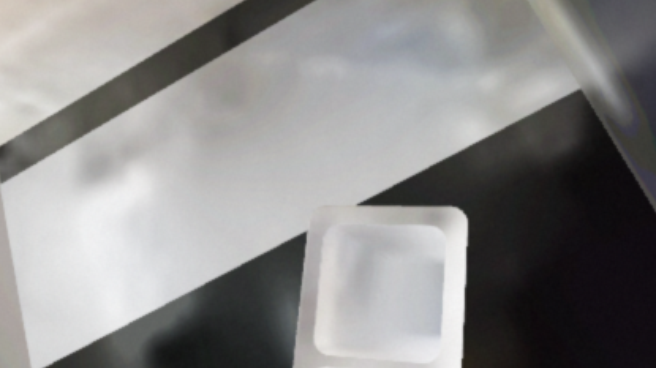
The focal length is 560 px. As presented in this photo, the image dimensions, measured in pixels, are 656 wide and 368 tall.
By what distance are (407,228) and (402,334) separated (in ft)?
0.19

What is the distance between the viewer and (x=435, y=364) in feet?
0.51

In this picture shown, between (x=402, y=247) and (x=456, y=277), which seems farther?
(x=402, y=247)

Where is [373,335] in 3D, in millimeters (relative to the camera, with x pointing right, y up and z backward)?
(17, -55, -202)

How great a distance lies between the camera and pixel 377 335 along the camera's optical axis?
0.668ft

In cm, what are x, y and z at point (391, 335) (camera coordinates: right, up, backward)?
(2.3, -5.6, -20.4)

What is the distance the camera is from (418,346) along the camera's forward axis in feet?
0.60

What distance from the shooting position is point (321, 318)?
0.576 ft

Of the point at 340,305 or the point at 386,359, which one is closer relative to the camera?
the point at 386,359

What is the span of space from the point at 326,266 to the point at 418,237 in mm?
31

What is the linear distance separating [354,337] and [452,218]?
0.191 feet

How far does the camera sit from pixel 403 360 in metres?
0.16

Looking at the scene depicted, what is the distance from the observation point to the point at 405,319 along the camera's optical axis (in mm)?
214

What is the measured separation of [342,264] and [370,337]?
0.03 metres

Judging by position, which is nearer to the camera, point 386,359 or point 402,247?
point 386,359

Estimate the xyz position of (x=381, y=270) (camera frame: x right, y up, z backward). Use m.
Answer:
(0.020, -0.033, -0.211)

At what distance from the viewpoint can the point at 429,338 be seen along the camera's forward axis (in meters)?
0.20

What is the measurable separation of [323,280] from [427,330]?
0.186 feet

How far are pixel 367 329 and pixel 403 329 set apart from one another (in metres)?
0.02

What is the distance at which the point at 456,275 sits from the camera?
0.16m

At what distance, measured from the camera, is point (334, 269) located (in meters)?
0.18
